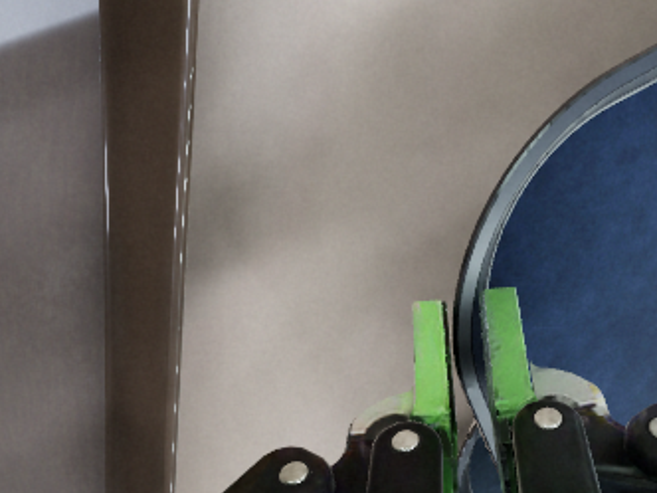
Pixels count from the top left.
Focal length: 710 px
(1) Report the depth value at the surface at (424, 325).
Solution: 6 inches or so.
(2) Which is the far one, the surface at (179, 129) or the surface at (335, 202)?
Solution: I think the surface at (335, 202).
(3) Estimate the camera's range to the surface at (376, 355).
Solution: 10 inches, roughly.
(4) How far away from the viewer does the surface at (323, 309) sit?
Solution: The surface at (323, 309) sits about 10 inches away.
